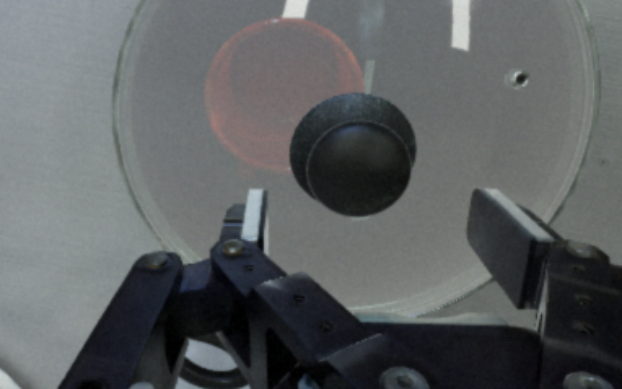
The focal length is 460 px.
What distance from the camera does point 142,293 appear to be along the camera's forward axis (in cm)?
9.8

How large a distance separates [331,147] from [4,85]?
0.923 ft

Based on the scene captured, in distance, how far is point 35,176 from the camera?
13.89 inches

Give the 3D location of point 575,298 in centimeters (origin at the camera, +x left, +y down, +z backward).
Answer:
(-4.9, 1.9, -9.7)

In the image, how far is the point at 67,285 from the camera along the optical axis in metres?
0.402

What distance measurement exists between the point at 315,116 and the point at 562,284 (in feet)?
0.433

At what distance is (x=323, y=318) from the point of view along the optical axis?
3.44 inches

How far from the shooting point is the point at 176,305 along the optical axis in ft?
0.354

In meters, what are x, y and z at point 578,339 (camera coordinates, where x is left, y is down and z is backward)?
(-0.044, 0.024, -0.086)

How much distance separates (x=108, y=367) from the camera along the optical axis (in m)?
0.080

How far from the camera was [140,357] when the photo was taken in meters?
0.083

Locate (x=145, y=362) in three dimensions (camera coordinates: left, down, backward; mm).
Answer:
(32, 31, -87)

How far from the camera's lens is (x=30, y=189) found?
0.358m

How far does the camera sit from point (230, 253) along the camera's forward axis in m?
0.114
